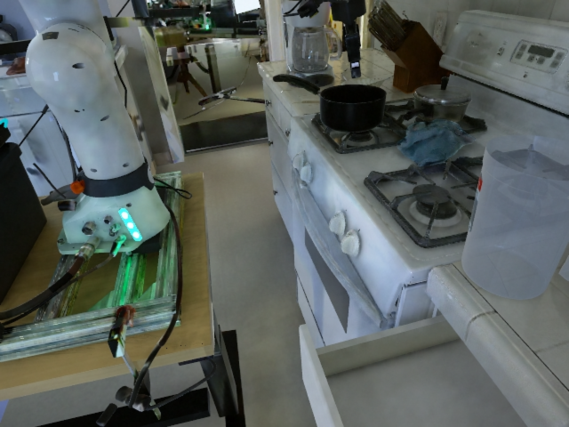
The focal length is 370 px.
what is distance of the coffee jug @ [317, 49] to the camera
(1) 288.0 centimetres
(2) 594.6 centimetres
(3) 139.5 centimetres
-> 3
distance from camera to the black saucepan @ [340, 116]?
(1) 54.6 centimetres
(2) 99.0 centimetres
-> 2
Compute the depth of the burner grate @ [412, 173] in camera coordinates.
(1) 126.9 centimetres
(2) 85.7 centimetres
-> 2
